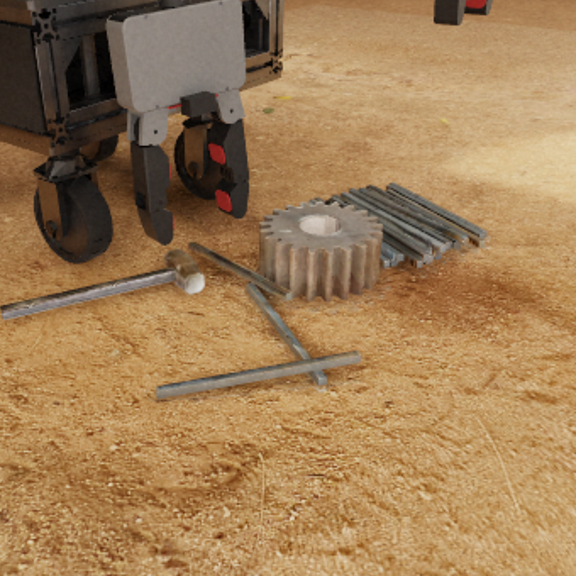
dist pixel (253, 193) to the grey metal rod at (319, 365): 60 cm.
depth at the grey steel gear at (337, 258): 105 cm.
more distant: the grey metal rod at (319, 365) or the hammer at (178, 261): The hammer.
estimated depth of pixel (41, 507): 69 cm.
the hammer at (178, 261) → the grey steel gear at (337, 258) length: 23 cm.
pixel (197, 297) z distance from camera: 107 cm.
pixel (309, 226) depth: 113 cm.
